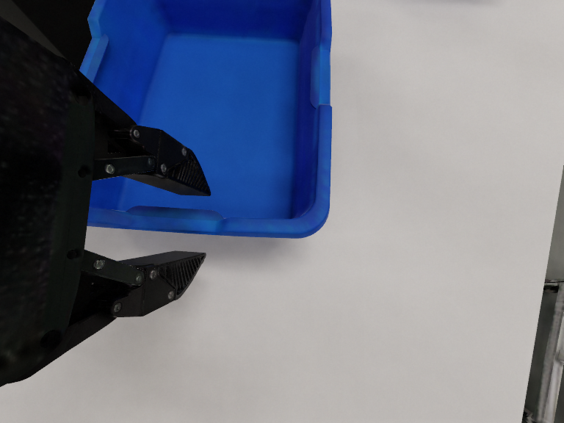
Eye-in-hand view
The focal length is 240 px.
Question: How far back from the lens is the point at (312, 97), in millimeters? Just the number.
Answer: 222

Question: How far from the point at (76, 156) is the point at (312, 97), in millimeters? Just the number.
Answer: 199

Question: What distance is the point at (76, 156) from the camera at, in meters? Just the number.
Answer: 0.067

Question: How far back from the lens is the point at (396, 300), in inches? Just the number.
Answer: 9.2

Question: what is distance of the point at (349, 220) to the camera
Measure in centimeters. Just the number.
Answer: 25.7

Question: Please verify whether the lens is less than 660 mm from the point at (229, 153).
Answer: yes

